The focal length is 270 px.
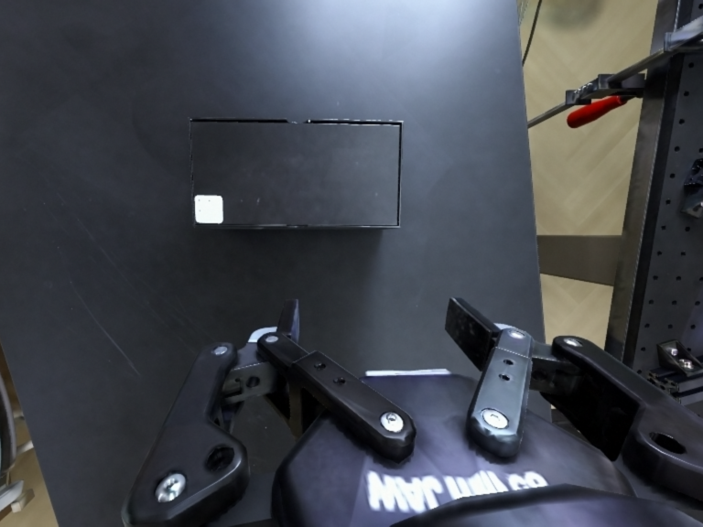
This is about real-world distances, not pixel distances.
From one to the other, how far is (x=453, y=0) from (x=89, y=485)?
30.02 inches

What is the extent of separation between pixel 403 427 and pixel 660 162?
0.48m

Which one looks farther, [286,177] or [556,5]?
[556,5]

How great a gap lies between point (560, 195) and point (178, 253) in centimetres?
136.3

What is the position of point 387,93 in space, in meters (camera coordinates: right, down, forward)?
(0.039, -0.202, 0.328)

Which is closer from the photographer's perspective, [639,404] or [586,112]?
[639,404]

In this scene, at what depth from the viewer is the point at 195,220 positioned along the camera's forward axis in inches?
9.63

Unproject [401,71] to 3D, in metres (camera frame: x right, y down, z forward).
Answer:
(0.055, -0.227, 0.328)

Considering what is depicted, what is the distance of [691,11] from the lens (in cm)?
33.3

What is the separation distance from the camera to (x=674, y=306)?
37.3 centimetres

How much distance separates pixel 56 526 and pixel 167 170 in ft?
5.86

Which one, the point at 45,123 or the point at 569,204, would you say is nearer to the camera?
the point at 45,123

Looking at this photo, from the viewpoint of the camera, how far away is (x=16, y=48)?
27.0cm

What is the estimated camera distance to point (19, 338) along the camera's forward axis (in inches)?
11.88

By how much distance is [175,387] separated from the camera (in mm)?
333

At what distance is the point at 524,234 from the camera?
1.210ft

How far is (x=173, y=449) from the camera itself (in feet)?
0.20

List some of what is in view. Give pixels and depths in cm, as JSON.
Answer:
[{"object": "black box", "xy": [303, 188], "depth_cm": 25.4}]
